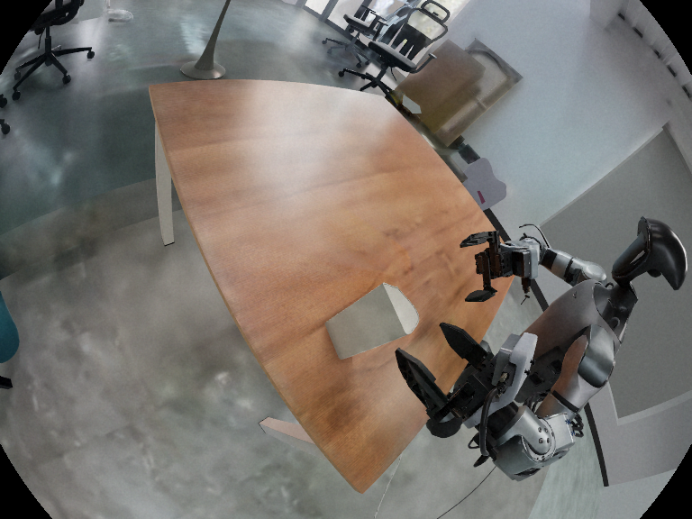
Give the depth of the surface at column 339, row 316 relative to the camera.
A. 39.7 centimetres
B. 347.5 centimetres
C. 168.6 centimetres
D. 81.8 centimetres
A
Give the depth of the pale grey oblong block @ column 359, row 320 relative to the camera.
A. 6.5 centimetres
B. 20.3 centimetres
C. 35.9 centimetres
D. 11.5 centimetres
C
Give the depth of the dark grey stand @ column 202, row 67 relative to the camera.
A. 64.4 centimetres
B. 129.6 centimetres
B
